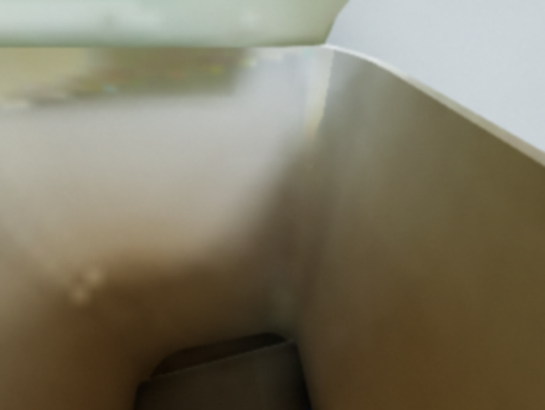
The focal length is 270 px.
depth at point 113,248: 0.088 m
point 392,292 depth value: 0.049 m
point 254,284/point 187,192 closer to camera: Point 187,192
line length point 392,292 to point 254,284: 0.076 m
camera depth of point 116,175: 0.073 m
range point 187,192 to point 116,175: 0.017 m
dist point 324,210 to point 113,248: 0.067 m
